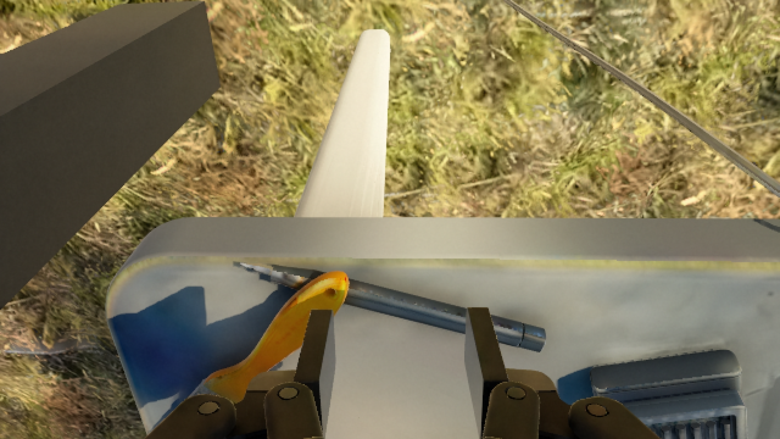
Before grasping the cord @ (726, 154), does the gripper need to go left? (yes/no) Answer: no
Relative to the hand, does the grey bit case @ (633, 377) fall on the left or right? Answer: Pretty sure it's right.
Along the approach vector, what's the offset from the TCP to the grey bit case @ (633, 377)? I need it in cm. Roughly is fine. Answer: About 7 cm, forward only.
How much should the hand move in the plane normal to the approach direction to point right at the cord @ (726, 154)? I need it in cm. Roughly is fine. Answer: You'd move 17 cm right and 2 cm up.
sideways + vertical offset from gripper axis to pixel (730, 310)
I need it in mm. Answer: In the tool frame, pointing the fingers straight at pixel (730, 310) calls for a shift of 151 mm right and 33 mm down.
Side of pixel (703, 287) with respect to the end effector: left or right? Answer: It's right for pixel (703, 287).
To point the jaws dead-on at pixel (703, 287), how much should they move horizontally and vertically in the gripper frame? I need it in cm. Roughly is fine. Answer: Move the gripper 14 cm right and 2 cm down.
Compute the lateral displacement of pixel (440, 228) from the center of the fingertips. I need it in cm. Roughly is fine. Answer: My estimate is 2 cm right.
